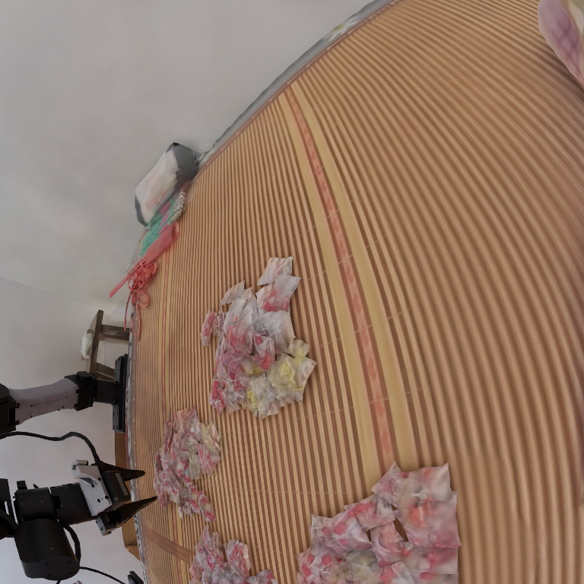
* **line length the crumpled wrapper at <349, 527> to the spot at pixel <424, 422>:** 4.0 in
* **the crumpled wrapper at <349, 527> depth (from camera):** 6.9 in
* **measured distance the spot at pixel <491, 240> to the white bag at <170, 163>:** 24.2 in
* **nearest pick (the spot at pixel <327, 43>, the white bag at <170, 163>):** The spot at pixel <327, 43>
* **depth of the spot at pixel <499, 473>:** 5.2 in
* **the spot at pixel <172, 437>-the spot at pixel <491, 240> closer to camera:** The spot at pixel <491, 240>
